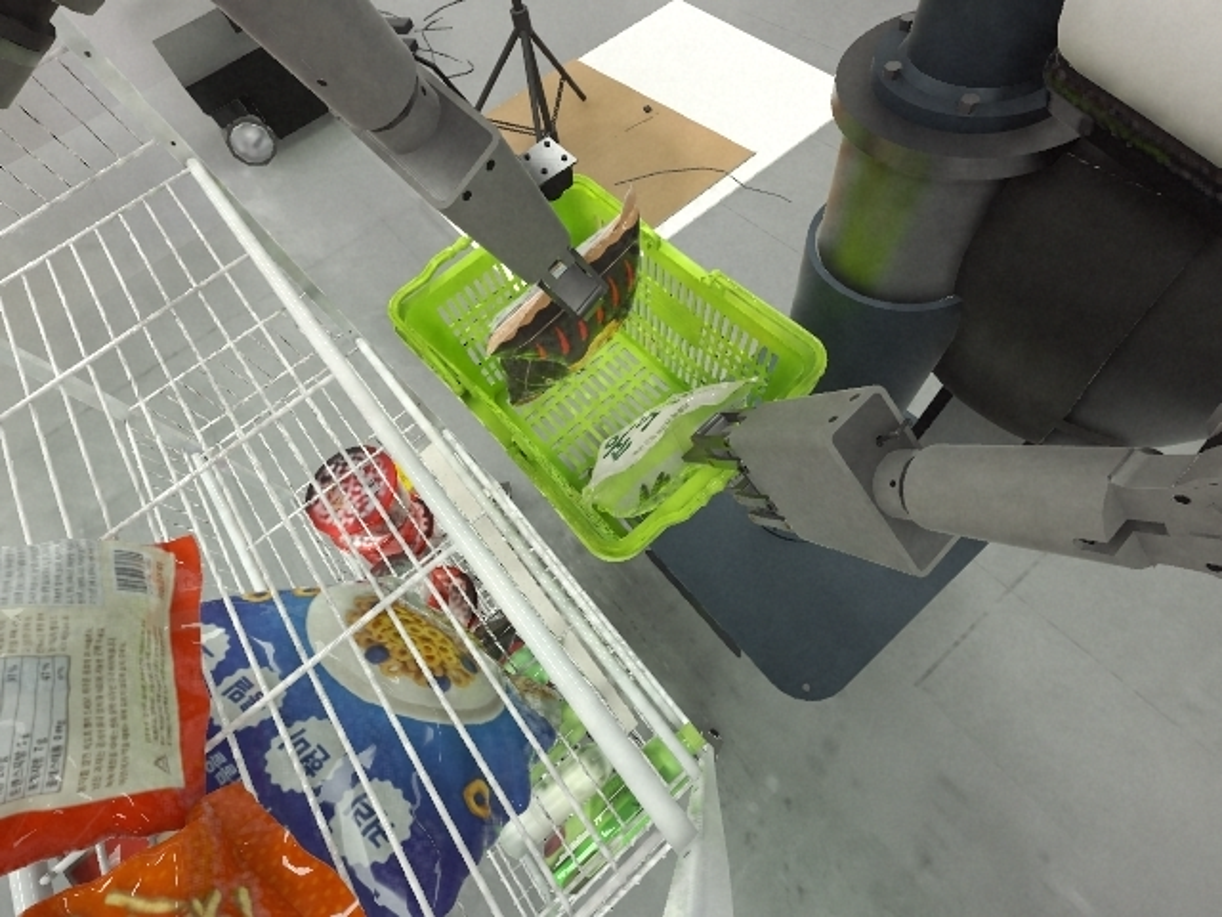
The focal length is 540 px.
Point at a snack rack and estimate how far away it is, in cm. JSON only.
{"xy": [707, 849], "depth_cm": 19.3}
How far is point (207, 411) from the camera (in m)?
1.59
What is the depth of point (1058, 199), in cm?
31.8
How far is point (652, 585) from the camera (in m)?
1.17
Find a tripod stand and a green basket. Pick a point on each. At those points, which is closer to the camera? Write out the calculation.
Tripod stand: at (520, 21), depth ≈ 151.5 cm
Green basket: at (495, 417), depth ≈ 47.9 cm
Comparison: 47.9 < 151.5
Answer: green basket
